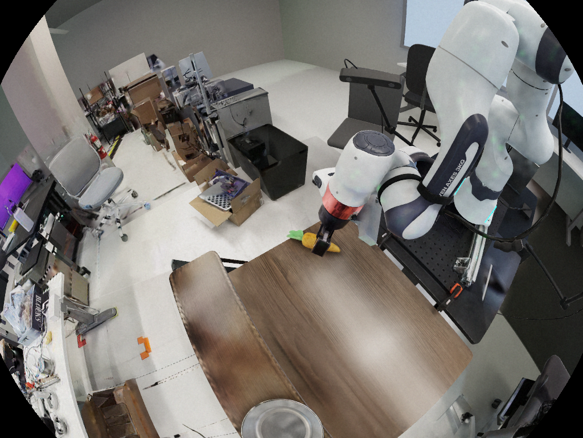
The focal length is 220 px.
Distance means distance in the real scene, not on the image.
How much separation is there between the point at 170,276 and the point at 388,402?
1.969 feet

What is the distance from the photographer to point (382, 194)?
1.244ft

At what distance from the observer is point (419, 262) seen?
1.829ft

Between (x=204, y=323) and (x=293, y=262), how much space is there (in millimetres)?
299

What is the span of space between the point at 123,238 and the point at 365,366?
2.023 meters

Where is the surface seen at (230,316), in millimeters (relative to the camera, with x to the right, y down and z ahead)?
(-123, 196, 402)

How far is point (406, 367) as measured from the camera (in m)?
0.399

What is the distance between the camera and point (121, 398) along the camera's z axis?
0.727 m

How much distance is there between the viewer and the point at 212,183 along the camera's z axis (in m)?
1.643

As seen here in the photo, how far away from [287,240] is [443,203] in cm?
45.7

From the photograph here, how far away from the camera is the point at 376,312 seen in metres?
0.500

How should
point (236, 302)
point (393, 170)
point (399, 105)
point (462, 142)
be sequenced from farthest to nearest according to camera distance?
1. point (399, 105)
2. point (236, 302)
3. point (393, 170)
4. point (462, 142)

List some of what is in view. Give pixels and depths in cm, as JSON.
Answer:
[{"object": "carton", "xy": [238, 218], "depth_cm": 155.0}, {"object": "plush toy", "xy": [308, 243], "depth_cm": 61.4}, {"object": "black tub", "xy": [291, 162], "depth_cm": 154.8}, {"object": "office chair", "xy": [97, 197], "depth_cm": 131.4}]

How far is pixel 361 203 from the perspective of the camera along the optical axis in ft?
1.338

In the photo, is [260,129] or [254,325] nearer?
[254,325]

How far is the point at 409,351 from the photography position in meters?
0.423

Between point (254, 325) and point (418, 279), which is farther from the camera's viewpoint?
point (418, 279)

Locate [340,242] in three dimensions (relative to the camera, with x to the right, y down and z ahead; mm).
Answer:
(144, 68, 640)
